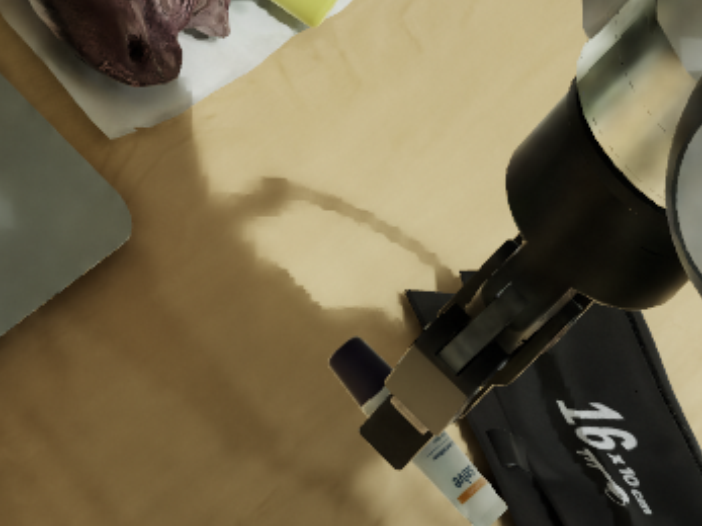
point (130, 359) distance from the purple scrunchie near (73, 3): 0.15 m.
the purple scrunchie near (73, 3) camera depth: 1.63 m.
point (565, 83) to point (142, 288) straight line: 0.29 m.
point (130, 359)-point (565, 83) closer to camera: Point (130, 359).
